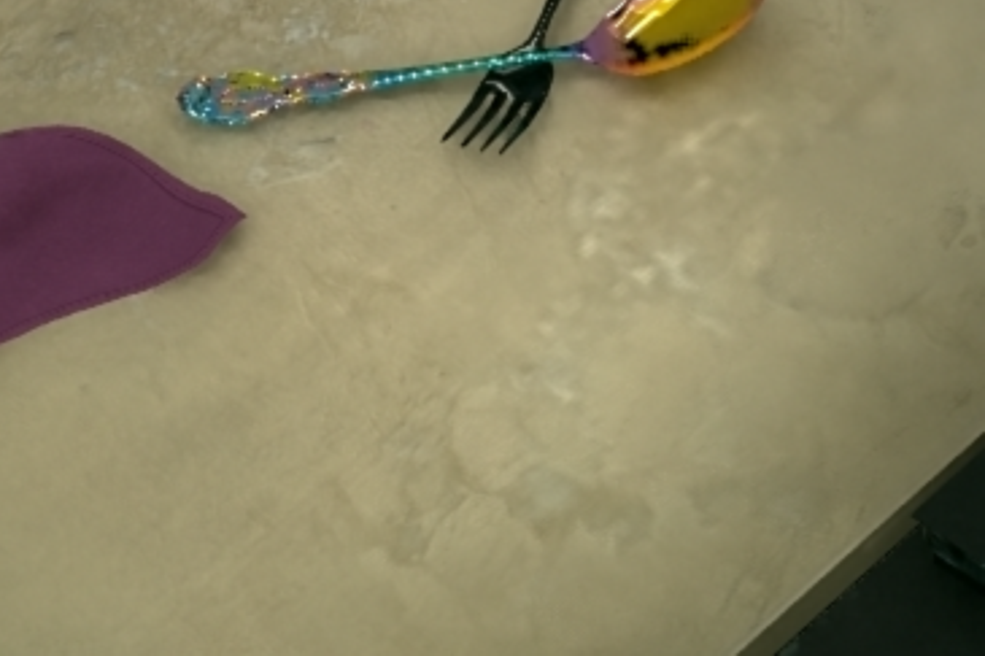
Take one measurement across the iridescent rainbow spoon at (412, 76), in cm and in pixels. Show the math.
Physical size ≈ 19.4 cm
Opposite edges: (199, 122), (760, 3)
Size in the image = sqrt((760 - 199)^2 + (122 - 3)^2) = 573 px
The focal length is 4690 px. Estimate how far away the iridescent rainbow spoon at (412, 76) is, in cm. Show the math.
Depth = focal length * physical size / size in the image = 4690 * 19.4 / 573 = 158.8 cm
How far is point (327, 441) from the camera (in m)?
1.494
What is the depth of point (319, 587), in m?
1.455
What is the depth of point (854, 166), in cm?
156.4
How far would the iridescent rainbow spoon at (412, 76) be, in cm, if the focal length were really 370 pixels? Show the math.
Depth = focal length * physical size / size in the image = 370 * 19.4 / 573 = 12.5 cm
